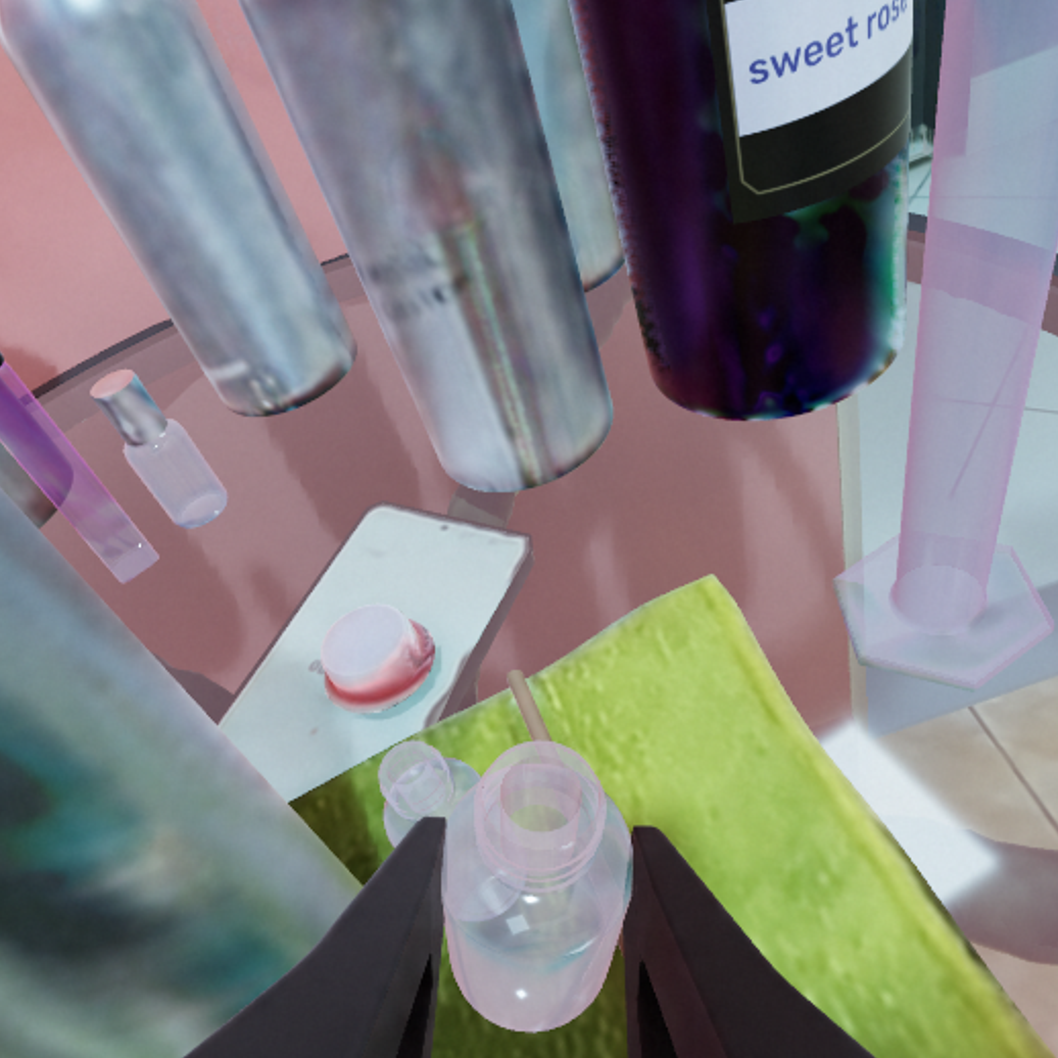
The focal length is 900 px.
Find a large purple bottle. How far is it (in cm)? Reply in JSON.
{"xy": [766, 174], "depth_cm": 24.3}
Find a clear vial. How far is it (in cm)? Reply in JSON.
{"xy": [566, 869], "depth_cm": 9.3}
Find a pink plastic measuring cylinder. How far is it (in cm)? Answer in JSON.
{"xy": [983, 266], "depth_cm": 15.2}
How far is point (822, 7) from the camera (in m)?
0.22
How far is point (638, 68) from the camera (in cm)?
23.5
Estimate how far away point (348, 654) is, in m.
0.26
